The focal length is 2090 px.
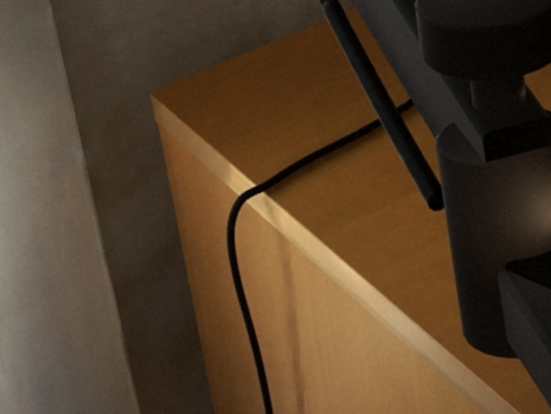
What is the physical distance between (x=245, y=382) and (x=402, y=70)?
2.802 ft

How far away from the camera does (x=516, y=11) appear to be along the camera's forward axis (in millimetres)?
411

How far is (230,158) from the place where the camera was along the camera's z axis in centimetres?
120.0

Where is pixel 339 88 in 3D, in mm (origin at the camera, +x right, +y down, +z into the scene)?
(38, -71, 1247)

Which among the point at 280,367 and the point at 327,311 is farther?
the point at 280,367

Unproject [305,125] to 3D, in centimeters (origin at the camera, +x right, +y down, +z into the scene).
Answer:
(1.7, -4.8, 121.8)

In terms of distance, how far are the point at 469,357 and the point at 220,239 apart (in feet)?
0.91

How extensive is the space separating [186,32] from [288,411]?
0.25 metres

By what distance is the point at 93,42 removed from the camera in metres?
1.28

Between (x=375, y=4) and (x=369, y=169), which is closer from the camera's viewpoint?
(x=375, y=4)

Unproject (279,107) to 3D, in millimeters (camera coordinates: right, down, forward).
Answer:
(2, -59, 1238)

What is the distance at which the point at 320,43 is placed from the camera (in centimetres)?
129.3

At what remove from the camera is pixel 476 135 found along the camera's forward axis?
16.87 inches

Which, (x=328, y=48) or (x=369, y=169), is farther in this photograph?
(x=328, y=48)

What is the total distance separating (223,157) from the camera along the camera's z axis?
1.20 metres

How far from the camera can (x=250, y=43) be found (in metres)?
1.35

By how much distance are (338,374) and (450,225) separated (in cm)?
74.1

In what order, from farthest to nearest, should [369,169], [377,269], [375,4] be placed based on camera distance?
[369,169], [377,269], [375,4]

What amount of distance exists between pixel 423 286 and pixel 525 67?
0.67 m

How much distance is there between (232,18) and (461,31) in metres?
0.93

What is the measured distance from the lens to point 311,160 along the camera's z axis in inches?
46.48

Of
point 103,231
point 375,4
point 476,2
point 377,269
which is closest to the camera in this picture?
point 476,2

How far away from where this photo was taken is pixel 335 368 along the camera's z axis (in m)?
1.18
